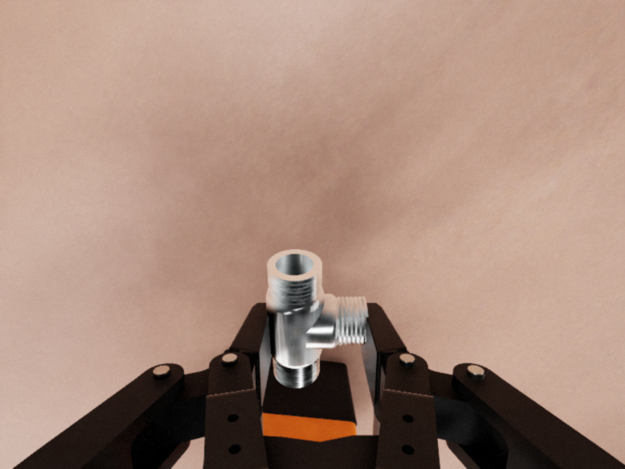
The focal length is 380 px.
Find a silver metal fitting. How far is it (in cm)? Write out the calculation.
Location: (295, 352)
Edge pixels: (268, 321), (367, 311)
Apparent span = sqrt((367 - 268)**2 + (321 - 311)**2) = 100 px
Physical span ~ 3.8 cm
Depth = focal length * physical span / apparent span = 380 * 3.8 / 100 = 14.4 cm
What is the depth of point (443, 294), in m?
0.214
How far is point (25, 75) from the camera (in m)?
0.148
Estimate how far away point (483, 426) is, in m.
0.107
